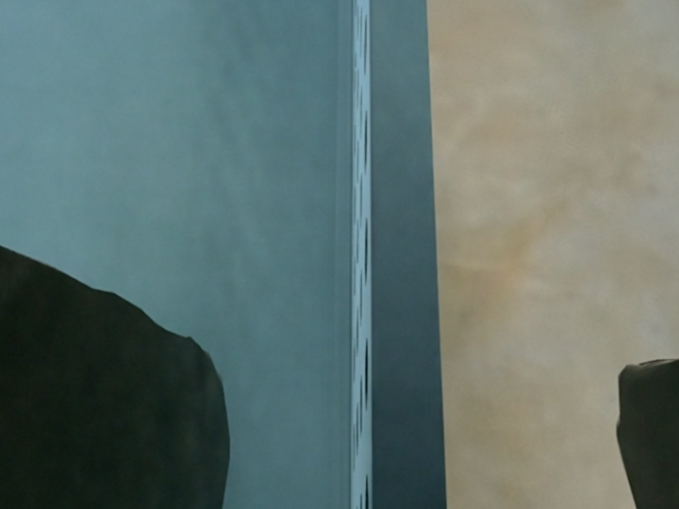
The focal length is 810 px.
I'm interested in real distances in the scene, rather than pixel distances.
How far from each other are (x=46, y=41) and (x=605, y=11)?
24.0cm

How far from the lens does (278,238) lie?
0.559 ft

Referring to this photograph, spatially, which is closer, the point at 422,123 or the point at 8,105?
the point at 422,123

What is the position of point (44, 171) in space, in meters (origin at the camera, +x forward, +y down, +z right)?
(0.178, -0.018, -0.064)

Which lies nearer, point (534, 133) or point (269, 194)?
point (269, 194)

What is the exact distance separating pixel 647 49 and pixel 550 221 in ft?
0.299

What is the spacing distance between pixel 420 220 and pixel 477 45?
0.896ft

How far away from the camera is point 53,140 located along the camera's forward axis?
18.1cm

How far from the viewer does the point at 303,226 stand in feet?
0.562

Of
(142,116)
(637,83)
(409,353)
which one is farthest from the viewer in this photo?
(637,83)

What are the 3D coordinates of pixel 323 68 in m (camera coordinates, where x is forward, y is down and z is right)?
(0.187, -0.043, -0.004)

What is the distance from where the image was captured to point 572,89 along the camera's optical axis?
32.5 centimetres

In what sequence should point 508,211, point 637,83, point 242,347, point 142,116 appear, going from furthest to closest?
point 637,83 → point 508,211 → point 142,116 → point 242,347

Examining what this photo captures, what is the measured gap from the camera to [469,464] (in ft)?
0.881

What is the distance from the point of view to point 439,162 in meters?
0.314

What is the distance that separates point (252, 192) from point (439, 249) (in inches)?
5.39

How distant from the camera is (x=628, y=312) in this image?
0.288 m

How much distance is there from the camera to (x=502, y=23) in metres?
0.339

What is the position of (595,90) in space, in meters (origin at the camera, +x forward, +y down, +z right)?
(0.324, -0.066, 0.103)

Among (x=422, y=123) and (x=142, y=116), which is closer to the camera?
(x=422, y=123)

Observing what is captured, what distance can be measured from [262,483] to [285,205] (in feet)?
0.189

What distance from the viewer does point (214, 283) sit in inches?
6.56

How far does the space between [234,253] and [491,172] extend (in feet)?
0.545
